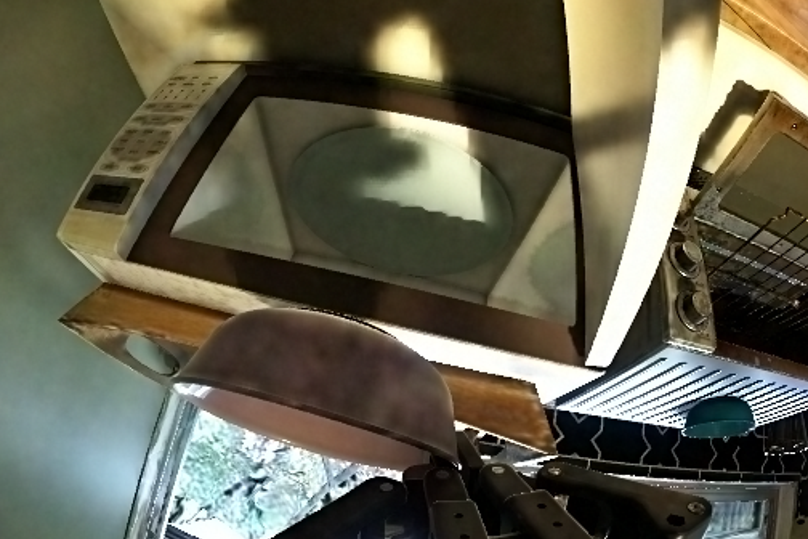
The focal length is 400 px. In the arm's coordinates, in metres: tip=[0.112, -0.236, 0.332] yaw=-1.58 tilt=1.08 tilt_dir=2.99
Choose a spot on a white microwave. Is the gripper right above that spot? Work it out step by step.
White microwave: pixel (424, 198)
Spot straight below the gripper: (492, 22)
Gap right in the image ≈ -0.037 m
Gap up in the image ≈ -0.231 m
Image right, in the arm's axes = (cos(yaw), sin(yaw)) = (cos(-1.58), sin(-1.58)) = (-0.009, -1.000)
Image up, in the arm's axes = (-sin(yaw), cos(yaw)) = (1.000, -0.009)
Move = gap right × image right + gap up × image up = -0.037 × (-0.009, -1.000) + (-0.231) × (1.000, -0.009) = (-0.231, 0.039) m
New position = tip + move = (0.112, -0.236) + (-0.231, 0.039) = (-0.119, -0.197) m
Distance to move = √((-0.231)² + 0.039²) = 0.234 m
Lined up (within 0.02 m)? 0.234 ≥ 0.02, so no
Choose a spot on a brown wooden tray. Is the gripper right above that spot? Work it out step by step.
Brown wooden tray: pixel (156, 313)
Spot straight below the gripper: (492, 22)
Gap right in the image ≈ -0.262 m
Gap up in the image ≈ -0.153 m
Image right, in the arm's axes = (cos(yaw), sin(yaw)) = (cos(-1.58), sin(-1.58)) = (-0.009, -1.000)
Image up, in the arm's axes = (-sin(yaw), cos(yaw)) = (1.000, -0.009)
Move = gap right × image right + gap up × image up = -0.262 × (-0.009, -1.000) + (-0.153) × (1.000, -0.009) = (-0.151, 0.263) m
New position = tip + move = (0.112, -0.236) + (-0.151, 0.263) = (-0.039, 0.027) m
Distance to move = √((-0.151)² + 0.263²) = 0.303 m
Lined up (within 0.02 m)? 0.303 ≥ 0.02, so no
